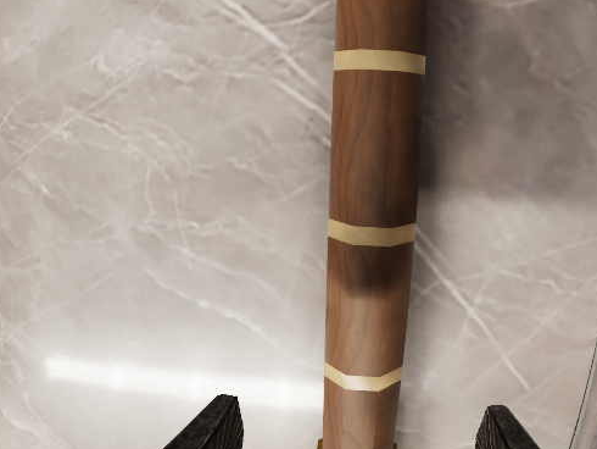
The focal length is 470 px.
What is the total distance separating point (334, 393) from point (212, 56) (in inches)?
4.45

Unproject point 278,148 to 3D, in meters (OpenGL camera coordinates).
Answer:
(-0.007, 0.024, -0.149)

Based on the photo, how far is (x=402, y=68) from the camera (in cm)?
11.0

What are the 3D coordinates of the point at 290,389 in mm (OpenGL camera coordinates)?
(-4, -61, -169)

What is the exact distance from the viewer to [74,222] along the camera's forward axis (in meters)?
0.167

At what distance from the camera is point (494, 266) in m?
0.147

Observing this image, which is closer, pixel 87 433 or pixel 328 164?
pixel 328 164

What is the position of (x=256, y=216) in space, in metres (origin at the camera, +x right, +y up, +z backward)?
(-0.014, 0.003, -0.155)

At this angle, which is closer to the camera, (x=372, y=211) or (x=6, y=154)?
(x=372, y=211)

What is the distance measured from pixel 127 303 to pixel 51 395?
0.073 m

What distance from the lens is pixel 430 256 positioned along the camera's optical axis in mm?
149

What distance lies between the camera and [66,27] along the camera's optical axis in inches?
5.91

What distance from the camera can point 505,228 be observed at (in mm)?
143

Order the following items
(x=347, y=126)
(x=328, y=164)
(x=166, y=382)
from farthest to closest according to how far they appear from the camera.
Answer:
(x=166, y=382) → (x=328, y=164) → (x=347, y=126)

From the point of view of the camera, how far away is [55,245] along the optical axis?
0.560 feet

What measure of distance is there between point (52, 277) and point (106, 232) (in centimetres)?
3.6

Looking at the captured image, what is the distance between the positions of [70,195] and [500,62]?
15.7 centimetres

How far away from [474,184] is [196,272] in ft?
0.323

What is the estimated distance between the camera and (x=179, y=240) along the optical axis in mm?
161

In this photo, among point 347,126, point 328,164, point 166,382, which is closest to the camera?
point 347,126

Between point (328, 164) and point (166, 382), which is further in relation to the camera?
point (166, 382)

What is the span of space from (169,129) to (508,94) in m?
0.111

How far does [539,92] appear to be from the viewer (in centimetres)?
13.2
